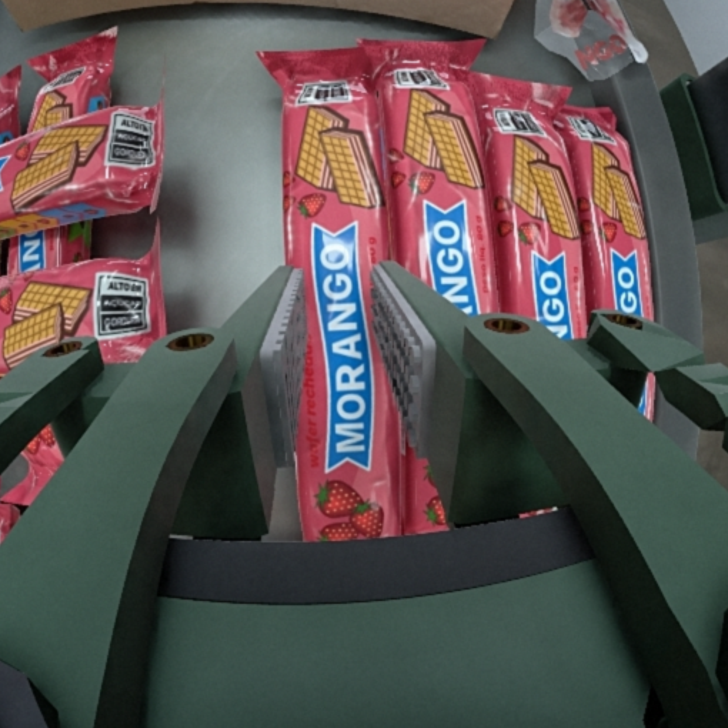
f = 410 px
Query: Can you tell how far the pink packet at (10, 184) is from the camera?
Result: 4.1 inches
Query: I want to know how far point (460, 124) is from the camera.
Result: 5.6 inches
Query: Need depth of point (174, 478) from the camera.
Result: 1.0 inches
